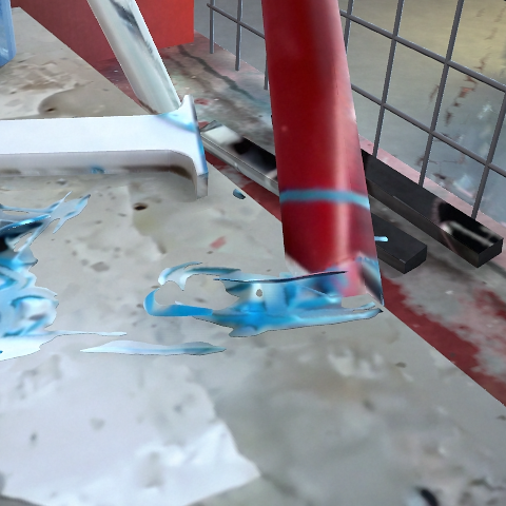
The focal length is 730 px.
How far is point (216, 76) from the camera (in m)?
0.746
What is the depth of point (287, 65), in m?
0.425
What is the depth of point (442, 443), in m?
0.287
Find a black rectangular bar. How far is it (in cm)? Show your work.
Position in the image: (413, 201)
Edge pixels: (415, 225), (434, 195)
Apparent size = √((434 − 415)² + (225 − 195)²) = 36 px
True size ≈ 2.6 cm
Depth = focal length × true size / apparent size = 730 × 2.6 / 36 = 52.7 cm
